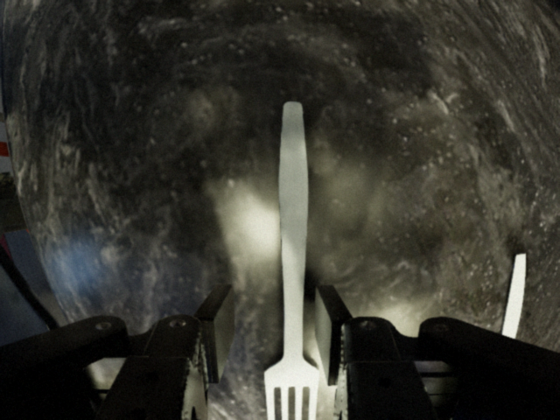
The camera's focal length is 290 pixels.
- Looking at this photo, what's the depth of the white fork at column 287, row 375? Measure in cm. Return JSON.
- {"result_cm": 11.9}
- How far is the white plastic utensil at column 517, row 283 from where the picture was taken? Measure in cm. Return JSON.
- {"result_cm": 11.6}
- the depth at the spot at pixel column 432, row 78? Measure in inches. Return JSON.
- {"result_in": 4.4}
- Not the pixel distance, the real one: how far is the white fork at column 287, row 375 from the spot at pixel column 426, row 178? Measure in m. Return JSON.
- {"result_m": 0.109}
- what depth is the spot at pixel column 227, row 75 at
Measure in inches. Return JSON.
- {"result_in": 4.5}
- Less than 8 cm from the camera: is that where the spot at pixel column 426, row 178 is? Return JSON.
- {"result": false}
